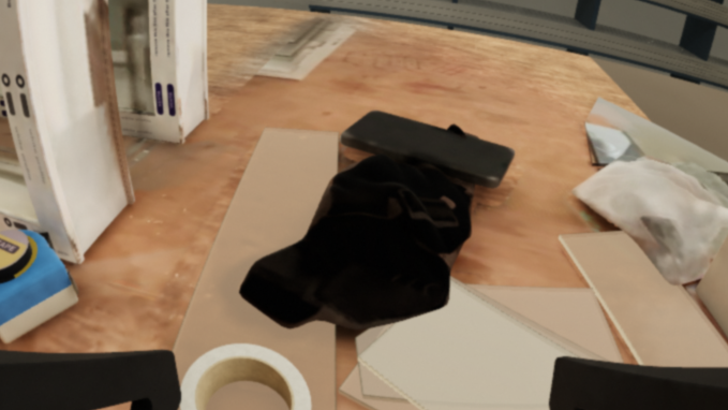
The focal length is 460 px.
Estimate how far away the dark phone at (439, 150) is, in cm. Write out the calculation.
Real size ≈ 14.1 cm
Endpoints: (351, 125), (508, 170)
Size in the image = √((508 − 351)² + (170 − 125)²) = 163 px
Depth = focal length × real size ÷ size in the image = 460 × 14.1 ÷ 163 = 39.8 cm
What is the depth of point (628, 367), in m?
0.067
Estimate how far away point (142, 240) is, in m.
0.280
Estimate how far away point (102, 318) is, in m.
0.216
